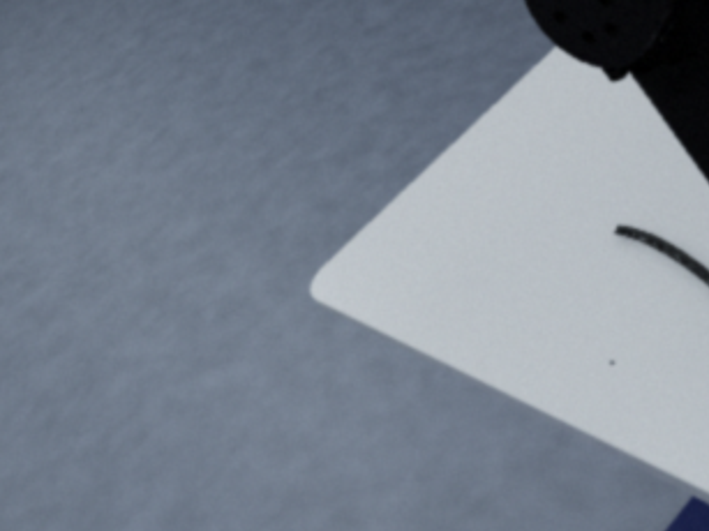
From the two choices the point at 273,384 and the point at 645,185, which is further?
the point at 273,384

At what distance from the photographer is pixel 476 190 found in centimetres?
104.6

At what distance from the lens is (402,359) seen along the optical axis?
2.106 m

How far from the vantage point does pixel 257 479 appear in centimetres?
205.9

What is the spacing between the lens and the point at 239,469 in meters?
2.102

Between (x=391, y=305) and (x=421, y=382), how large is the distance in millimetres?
1076

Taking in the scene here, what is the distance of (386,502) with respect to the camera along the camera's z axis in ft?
6.125

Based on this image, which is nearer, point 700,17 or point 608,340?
point 700,17

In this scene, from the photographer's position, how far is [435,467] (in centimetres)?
187.0

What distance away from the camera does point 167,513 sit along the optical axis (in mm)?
2109

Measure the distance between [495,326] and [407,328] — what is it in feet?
0.279

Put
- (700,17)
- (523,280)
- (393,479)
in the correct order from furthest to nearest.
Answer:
(393,479)
(523,280)
(700,17)

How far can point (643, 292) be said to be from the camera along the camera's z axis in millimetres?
838

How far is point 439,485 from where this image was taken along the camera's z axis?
1836mm

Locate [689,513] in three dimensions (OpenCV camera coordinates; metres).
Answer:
(0.421, 0.313, 1.403)

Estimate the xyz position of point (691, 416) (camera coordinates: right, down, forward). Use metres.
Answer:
(0.221, 0.099, 0.729)

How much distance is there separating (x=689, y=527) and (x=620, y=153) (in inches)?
24.34

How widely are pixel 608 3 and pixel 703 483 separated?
0.381 metres

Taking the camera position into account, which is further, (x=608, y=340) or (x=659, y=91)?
(x=608, y=340)

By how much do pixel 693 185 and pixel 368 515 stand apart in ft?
3.623

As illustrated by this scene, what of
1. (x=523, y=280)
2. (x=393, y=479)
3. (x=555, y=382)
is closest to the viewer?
(x=555, y=382)

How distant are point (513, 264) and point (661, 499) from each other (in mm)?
814

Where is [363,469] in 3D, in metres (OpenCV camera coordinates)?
(0.016, 0.349, 1.946)
